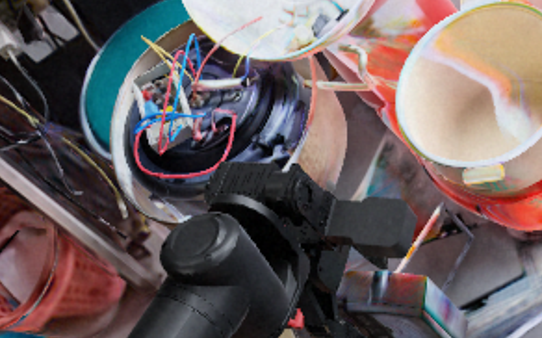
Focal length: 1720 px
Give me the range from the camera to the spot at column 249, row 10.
approx. 1.89 metres
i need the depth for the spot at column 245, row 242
approx. 1.48 metres
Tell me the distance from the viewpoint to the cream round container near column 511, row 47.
approx. 1.84 metres
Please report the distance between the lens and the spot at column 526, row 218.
approx. 1.76 metres
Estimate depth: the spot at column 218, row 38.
approx. 1.85 metres
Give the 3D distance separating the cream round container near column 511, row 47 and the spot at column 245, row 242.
approx. 0.50 metres
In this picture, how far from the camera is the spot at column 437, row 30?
approx. 1.81 metres
